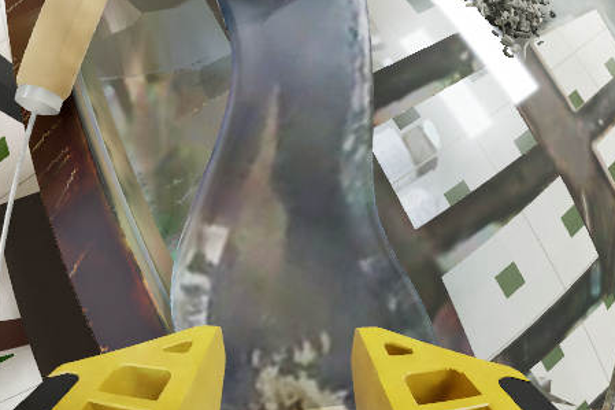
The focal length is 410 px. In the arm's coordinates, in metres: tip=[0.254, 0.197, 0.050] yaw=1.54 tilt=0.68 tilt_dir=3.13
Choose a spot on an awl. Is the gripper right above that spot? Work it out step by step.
Awl: at (56, 48)
Spot straight below the gripper: (288, 323)
Offset right in the image ≈ -0.079 m
Offset up in the image ≈ 0.084 m
Image right, in the arm's axes = (cos(yaw), sin(yaw)) = (cos(1.54), sin(1.54)) = (0.031, 1.000)
Image up, in the arm's axes = (-sin(yaw), cos(yaw)) = (-1.000, 0.031)
Move = offset right × image right + offset up × image up = -0.079 × (0.031, 1.000) + 0.084 × (-1.000, 0.031) = (-0.086, -0.076) m
Goal = tip + move = (0.254, 0.197) + (-0.086, -0.076) = (0.168, 0.121) m
Distance to move = √((-0.086)² + (-0.076)²) = 0.115 m
Lined up (within 0.02 m)? 0.115 ≥ 0.02, so no
